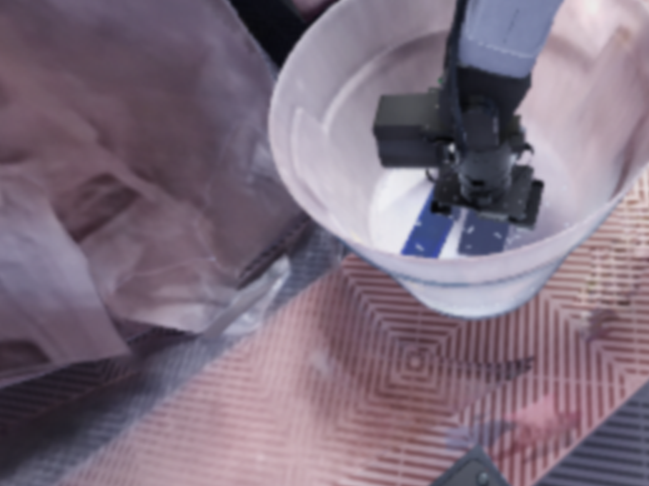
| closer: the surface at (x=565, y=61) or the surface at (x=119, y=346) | the surface at (x=565, y=61) |
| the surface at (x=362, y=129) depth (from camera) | 0.461 metres |
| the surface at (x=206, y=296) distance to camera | 0.638 metres |
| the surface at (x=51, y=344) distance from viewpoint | 0.530 metres |
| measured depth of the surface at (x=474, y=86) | 0.247 metres |
